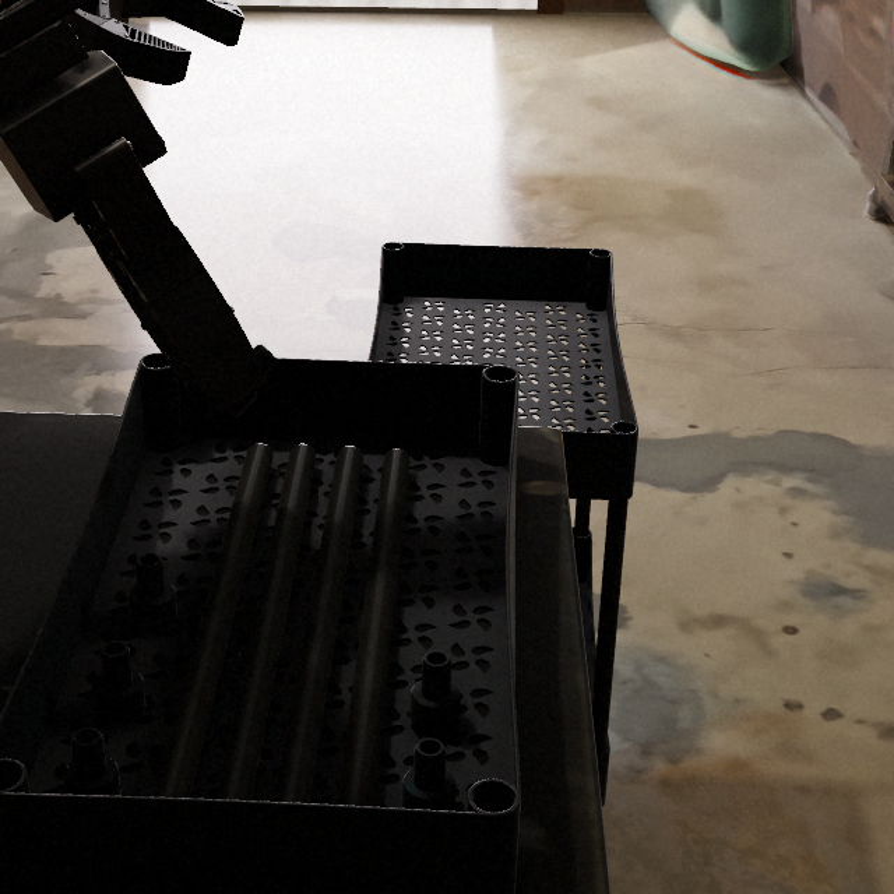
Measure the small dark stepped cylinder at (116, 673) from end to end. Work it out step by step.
Actual span ≈ 3.3 cm
Edges: (113, 641), (122, 723)
Apparent span = √((122 − 113)² + (723 − 641)²) = 82 px
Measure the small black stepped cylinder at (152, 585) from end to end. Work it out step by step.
Actual span ≈ 3.4 cm
Edges: (152, 553), (152, 631)
Apparent span = 631 − 553 = 78 px
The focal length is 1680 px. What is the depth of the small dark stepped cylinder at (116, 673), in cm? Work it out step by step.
Depth = focal length × actual span ÷ apparent span = 1680 × 3.3 ÷ 82 = 67.6 cm
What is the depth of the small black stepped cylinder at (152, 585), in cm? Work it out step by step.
Depth = focal length × actual span ÷ apparent span = 1680 × 3.4 ÷ 78 = 73.2 cm
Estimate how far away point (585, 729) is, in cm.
67.8
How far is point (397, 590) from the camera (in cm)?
75.3
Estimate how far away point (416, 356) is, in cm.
129.9
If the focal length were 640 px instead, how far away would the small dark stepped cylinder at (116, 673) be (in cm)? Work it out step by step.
Depth = focal length × actual span ÷ apparent span = 640 × 3.3 ÷ 82 = 25.8 cm
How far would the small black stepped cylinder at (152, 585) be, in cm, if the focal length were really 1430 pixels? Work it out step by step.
Depth = focal length × actual span ÷ apparent span = 1430 × 3.4 ÷ 78 = 62.3 cm
